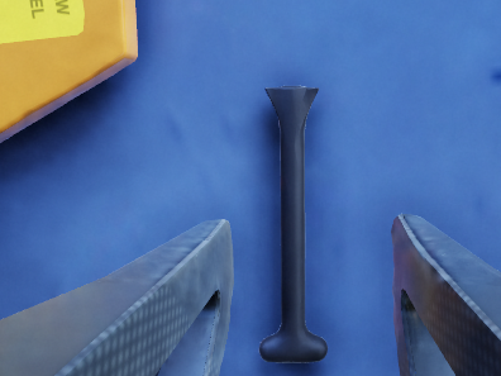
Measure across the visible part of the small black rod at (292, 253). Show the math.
Real span ≈ 6.0 cm
Edges: (292, 86), (292, 363)
Span in pixels = 363 - 86 = 277 px
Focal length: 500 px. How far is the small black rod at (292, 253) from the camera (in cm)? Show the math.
Depth = focal length × real span / span in pixels = 500 × 6.0 / 277 = 10.8 cm
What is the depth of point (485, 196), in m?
0.113
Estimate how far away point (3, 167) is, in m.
0.111
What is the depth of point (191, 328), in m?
0.084
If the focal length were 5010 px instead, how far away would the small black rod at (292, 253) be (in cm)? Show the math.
Depth = focal length × real span / span in pixels = 5010 × 6.0 / 277 = 108.5 cm
